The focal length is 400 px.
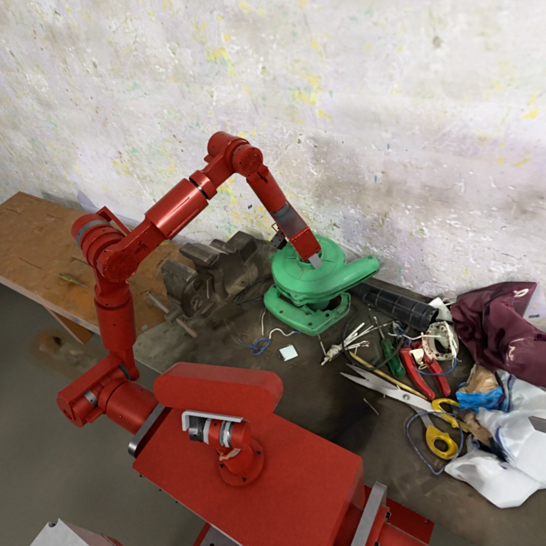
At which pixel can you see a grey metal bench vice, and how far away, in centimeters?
[223, 269], 104.1 centimeters

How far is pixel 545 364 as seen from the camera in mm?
724

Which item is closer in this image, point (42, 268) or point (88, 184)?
point (42, 268)

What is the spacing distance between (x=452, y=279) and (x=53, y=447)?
1741 mm

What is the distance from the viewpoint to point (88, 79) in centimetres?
107.1

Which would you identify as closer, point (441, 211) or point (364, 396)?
point (441, 211)

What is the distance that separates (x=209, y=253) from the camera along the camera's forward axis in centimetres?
98.2

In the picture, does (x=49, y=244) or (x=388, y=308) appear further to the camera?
(x=49, y=244)

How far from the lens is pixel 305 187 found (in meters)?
0.932

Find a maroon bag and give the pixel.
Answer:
(489, 314)

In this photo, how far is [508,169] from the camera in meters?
0.664

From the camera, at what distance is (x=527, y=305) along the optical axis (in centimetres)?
80.8

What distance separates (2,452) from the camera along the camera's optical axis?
175.1cm

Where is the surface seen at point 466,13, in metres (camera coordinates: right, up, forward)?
(0.265, 0.355, 0.548)

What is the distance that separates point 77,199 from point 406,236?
1.357 metres

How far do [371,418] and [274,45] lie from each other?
29.22 inches

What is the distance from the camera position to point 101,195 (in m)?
1.509

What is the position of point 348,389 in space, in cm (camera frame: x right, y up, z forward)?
(16.4, -25.3, 87.1)

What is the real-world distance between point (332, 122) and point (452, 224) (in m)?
0.309
